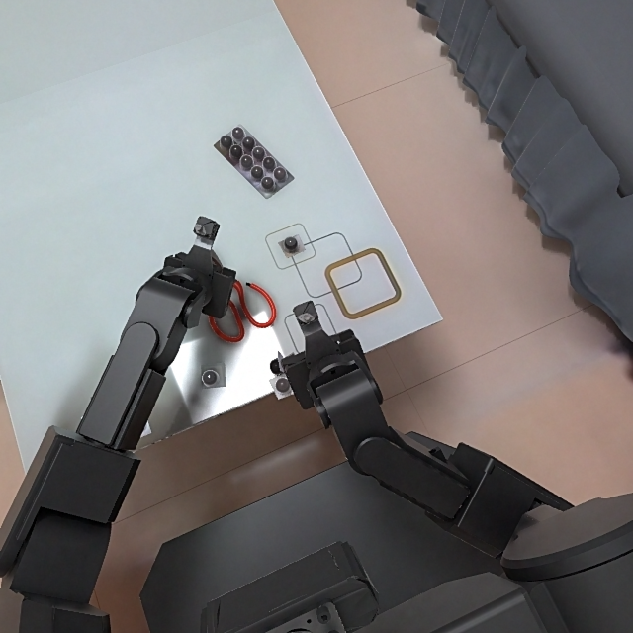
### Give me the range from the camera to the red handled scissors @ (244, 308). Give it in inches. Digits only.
35.9

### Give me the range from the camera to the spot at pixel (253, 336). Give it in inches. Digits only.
35.7

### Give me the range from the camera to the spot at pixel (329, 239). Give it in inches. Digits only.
37.8

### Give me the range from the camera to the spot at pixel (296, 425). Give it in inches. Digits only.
50.3

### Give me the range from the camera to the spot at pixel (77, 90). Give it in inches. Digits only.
41.9

